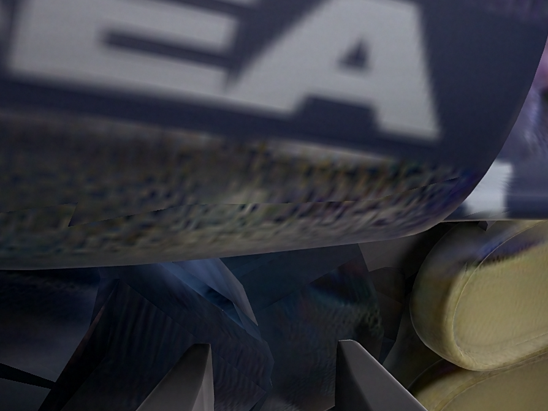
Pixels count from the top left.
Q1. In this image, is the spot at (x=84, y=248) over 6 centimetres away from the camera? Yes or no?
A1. Yes

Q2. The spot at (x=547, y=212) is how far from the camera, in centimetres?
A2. 13.5 centimetres

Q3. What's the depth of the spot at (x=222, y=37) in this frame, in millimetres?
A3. 66 millimetres

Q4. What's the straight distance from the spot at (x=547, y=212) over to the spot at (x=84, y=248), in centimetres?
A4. 9.2 centimetres

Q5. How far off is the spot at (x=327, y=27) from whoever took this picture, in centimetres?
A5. 7.0 centimetres

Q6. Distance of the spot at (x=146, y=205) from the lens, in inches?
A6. 2.9 inches

